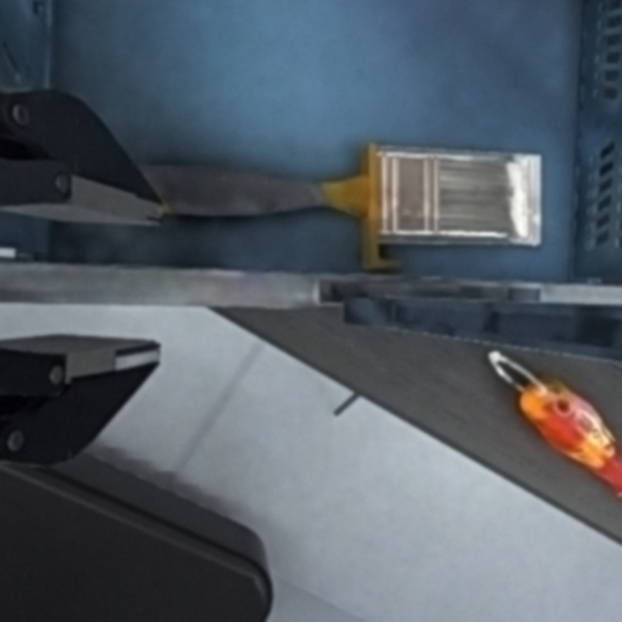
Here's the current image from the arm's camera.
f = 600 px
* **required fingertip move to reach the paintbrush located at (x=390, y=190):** Right: 5.8 cm, up: 4.9 cm, forward: 16.1 cm.
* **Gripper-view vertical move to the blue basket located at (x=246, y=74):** Up.
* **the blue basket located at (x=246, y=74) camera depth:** 30.2 cm.
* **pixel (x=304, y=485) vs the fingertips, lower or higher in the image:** Lower.
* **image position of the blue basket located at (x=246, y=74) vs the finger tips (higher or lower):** Higher.
